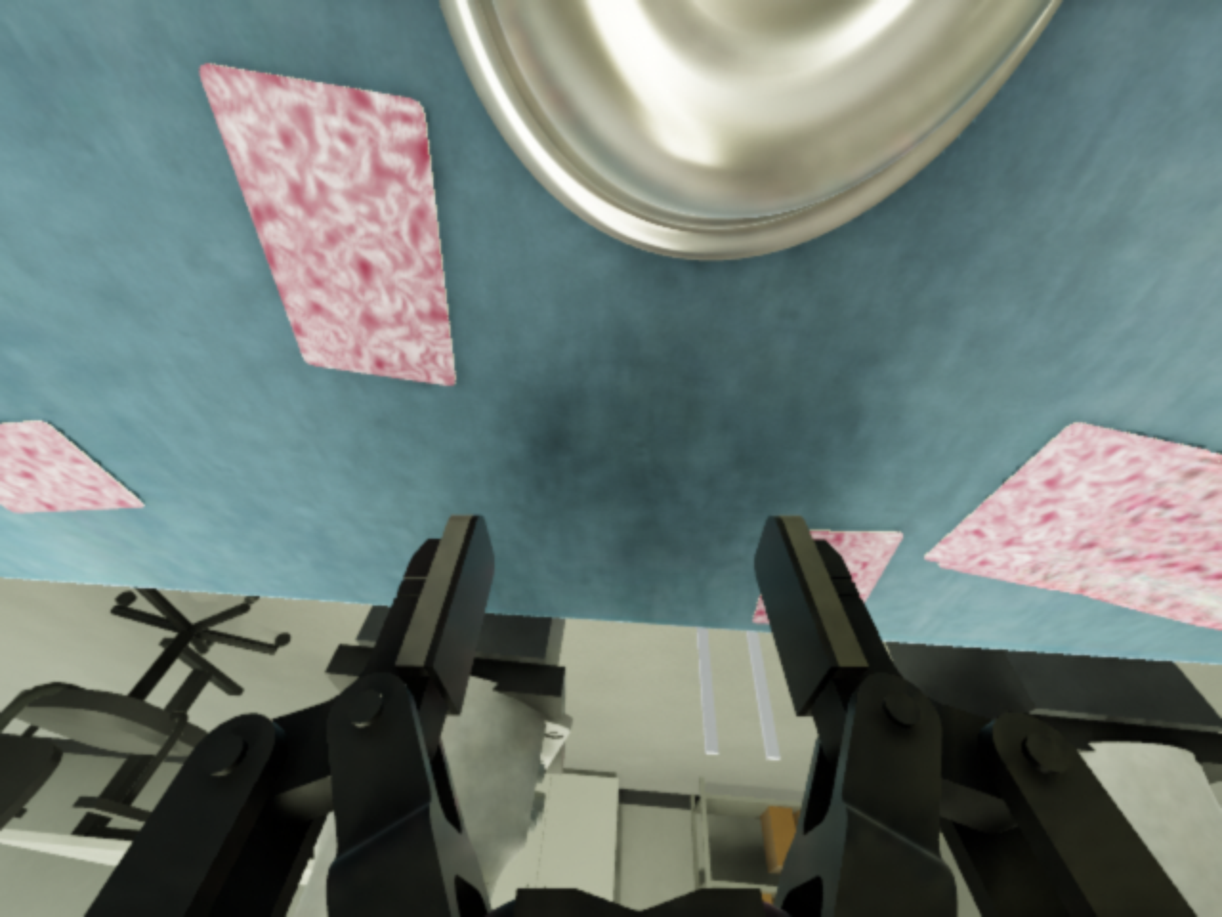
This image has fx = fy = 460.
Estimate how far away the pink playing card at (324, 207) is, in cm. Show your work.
Physical span ≈ 8.6 cm
Opposite edges: (310, 80), (344, 370)
Apparent span = √((344 − 310)² + (370 − 80)²) = 292 px
Distance = focal length × physical span / apparent span = 460 × 8.6 / 292 = 13.5 cm
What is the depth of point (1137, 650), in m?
0.267
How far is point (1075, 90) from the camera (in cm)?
10.7
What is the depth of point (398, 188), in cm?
12.9
